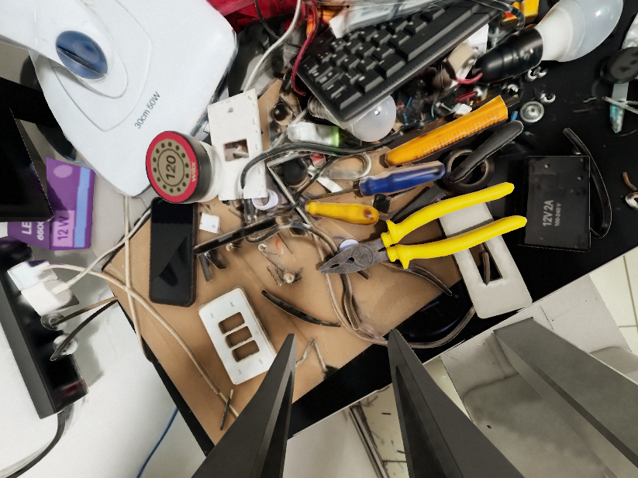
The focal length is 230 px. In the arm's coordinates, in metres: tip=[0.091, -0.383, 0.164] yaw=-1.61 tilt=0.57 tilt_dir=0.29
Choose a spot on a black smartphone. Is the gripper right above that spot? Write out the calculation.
Black smartphone: pixel (164, 281)
Where the gripper would land: (363, 271)
Offset right in the image ≈ -0.290 m
Offset up in the image ≈ -0.026 m
Image right, in the arm's axes = (cos(yaw), sin(yaw)) = (cos(-1.61), sin(-1.61)) = (-0.039, -0.999)
Image up, in the arm's axes = (-sin(yaw), cos(yaw)) = (0.999, -0.039)
Move = offset right × image right + offset up × image up = -0.290 × (-0.039, -0.999) + (-0.026) × (0.999, -0.039) = (-0.015, 0.291) m
Goal = tip + move = (0.091, -0.383) + (-0.015, 0.291) = (0.076, -0.092) m
Length of the move = √((-0.015)² + 0.291²) = 0.291 m
Lined up (within 0.02 m)? 0.291 ≥ 0.02, so no
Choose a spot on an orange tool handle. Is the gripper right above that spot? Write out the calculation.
Orange tool handle: pixel (487, 116)
Where the gripper would land: (363, 271)
Offset right in the image ≈ 0.127 m
Offset up in the image ≈ 0.168 m
Image right, in the arm's axes = (cos(yaw), sin(yaw)) = (cos(-1.61), sin(-1.61)) = (-0.039, -0.999)
Image up, in the arm's axes = (-sin(yaw), cos(yaw)) = (0.999, -0.039)
Move = offset right × image right + offset up × image up = 0.127 × (-0.039, -0.999) + 0.168 × (0.999, -0.039) = (0.163, -0.133) m
Goal = tip + move = (0.091, -0.383) + (0.163, -0.133) = (0.254, -0.516) m
Length of the move = √(0.163² + (-0.133)²) = 0.210 m
Lined up (within 0.02 m)? 0.210 ≥ 0.02, so no
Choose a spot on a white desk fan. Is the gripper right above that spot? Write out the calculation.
White desk fan: pixel (137, 19)
Where the gripper would land: (363, 271)
Offset right in the image ≈ -0.256 m
Offset up in the image ≈ 0.295 m
Image right, in the arm's axes = (cos(yaw), sin(yaw)) = (cos(-1.61), sin(-1.61)) = (-0.039, -0.999)
Image up, in the arm's axes = (-sin(yaw), cos(yaw)) = (0.999, -0.039)
Move = offset right × image right + offset up × image up = -0.256 × (-0.039, -0.999) + 0.295 × (0.999, -0.039) = (0.305, 0.244) m
Goal = tip + move = (0.091, -0.383) + (0.305, 0.244) = (0.396, -0.139) m
Length of the move = √(0.305² + 0.244²) = 0.391 m
Lined up (within 0.02 m)? 0.391 ≥ 0.02, so no
